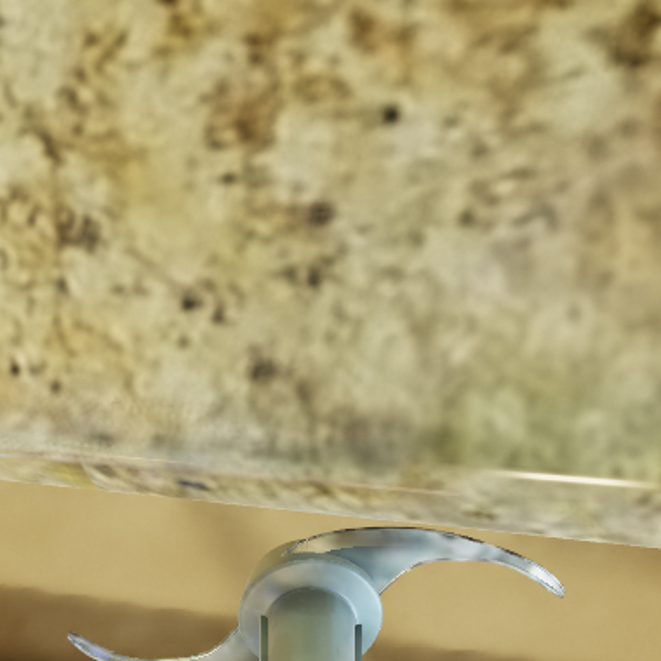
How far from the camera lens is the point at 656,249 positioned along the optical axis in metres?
0.136

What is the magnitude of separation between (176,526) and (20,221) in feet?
0.550

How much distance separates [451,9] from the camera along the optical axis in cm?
14.5

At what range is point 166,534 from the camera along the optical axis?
1.041ft

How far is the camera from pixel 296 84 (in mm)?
153

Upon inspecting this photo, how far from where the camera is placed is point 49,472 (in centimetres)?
17.4

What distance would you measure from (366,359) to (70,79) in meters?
0.073

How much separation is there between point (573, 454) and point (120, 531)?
0.216m

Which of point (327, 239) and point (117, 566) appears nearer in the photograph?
point (327, 239)

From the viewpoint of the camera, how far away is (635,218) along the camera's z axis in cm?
13.7

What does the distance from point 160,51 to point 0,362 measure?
6.2 cm

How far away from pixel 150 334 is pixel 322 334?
0.031m

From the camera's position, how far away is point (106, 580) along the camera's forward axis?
325mm

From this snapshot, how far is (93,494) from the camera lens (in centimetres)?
32.6

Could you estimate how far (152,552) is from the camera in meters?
0.319

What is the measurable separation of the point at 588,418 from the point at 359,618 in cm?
7.7

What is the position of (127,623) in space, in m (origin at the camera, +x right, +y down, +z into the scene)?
(-0.068, 0.097, 0.322)

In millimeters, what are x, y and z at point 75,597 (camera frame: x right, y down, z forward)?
(-87, 91, 329)

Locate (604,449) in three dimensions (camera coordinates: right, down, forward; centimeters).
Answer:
(3.9, 1.7, 13.9)
